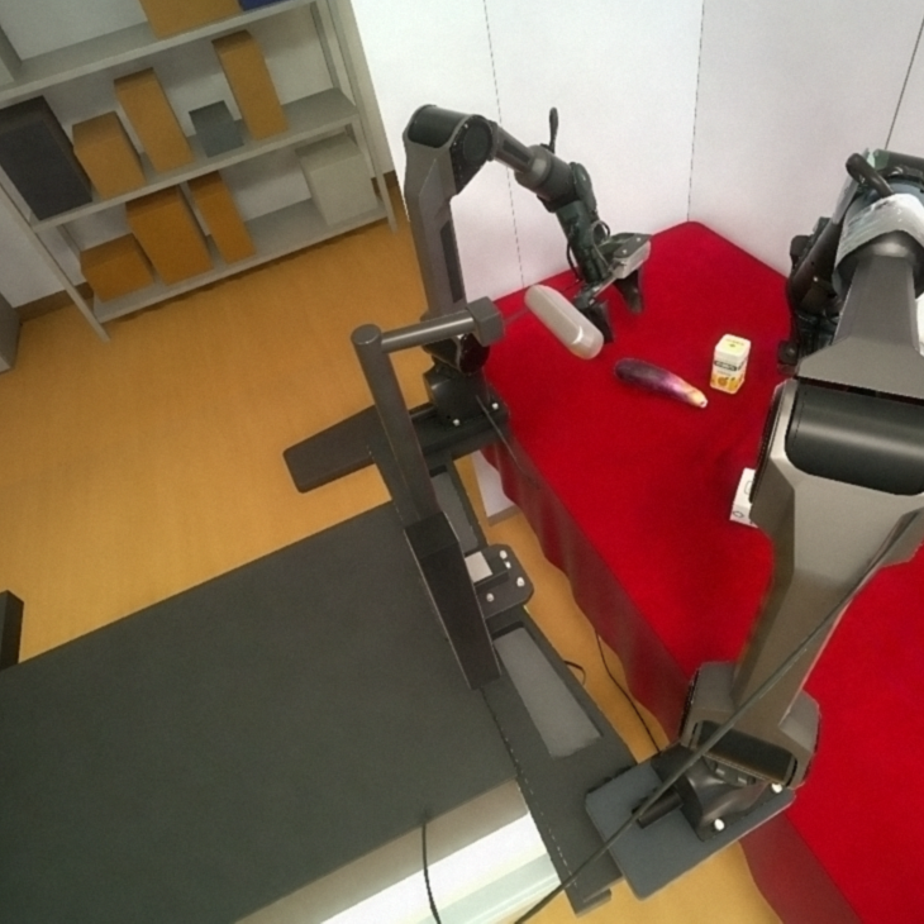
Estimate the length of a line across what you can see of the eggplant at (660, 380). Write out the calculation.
Physical span ≈ 14.8 cm
Edges: (615, 365), (703, 395)
Span in the image = √((703 − 615)² + (395 − 365)²) = 93 px
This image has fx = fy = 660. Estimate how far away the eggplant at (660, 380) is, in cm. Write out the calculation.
Distance from the camera = focal length × physical span / span in the image = 660 × 14.8 / 93 = 105.0 cm
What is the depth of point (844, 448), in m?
0.37
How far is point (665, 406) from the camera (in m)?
1.06
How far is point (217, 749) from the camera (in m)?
0.78
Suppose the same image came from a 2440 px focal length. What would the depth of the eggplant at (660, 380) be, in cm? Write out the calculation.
Distance from the camera = focal length × physical span / span in the image = 2440 × 14.8 / 93 = 388.3 cm
